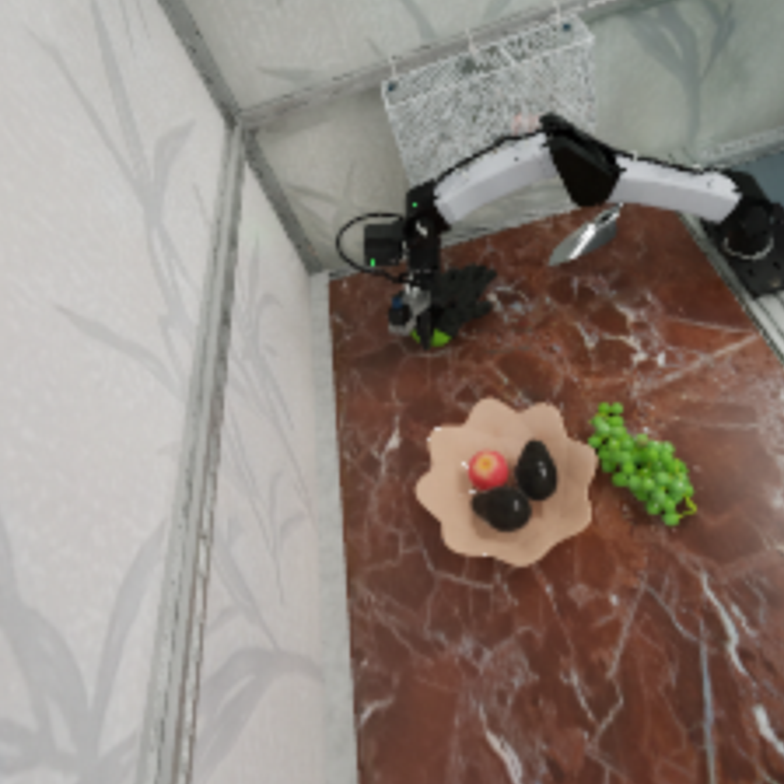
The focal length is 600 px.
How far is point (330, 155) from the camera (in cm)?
116.1
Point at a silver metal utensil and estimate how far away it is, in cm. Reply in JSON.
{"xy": [565, 250], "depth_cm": 112.6}
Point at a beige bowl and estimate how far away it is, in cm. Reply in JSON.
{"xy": [453, 505], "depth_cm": 86.9}
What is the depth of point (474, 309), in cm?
106.9
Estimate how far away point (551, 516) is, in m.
0.826
